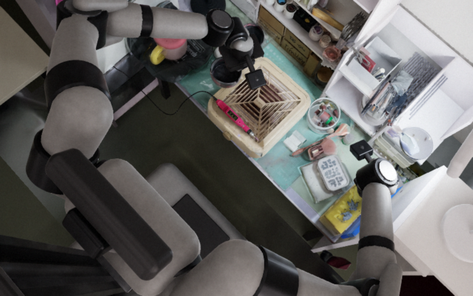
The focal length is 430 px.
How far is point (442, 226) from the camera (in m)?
0.889
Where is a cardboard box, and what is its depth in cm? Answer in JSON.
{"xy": [266, 16], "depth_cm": 126.2}
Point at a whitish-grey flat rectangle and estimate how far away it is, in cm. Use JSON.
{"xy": [319, 189], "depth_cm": 119.3}
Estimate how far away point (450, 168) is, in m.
0.815
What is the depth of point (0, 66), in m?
1.294
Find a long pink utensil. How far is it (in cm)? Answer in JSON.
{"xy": [342, 127], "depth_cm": 123.7}
